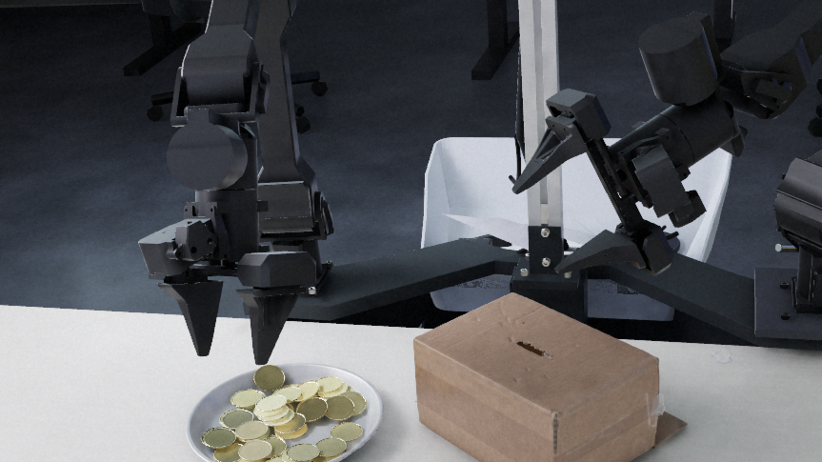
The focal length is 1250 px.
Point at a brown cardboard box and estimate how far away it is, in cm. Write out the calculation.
Location: (599, 388)
Endpoints: (439, 325), (639, 455)
Apparent size = sqrt((639 - 439)**2 + (455 - 325)**2) = 239 px
Physical size ~ 22.5 cm
Depth = focal length * physical size / apparent size = 1250 * 22.5 / 239 = 117.7 cm
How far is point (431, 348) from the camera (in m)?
1.199
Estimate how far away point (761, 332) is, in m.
1.305
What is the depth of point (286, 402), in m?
1.300
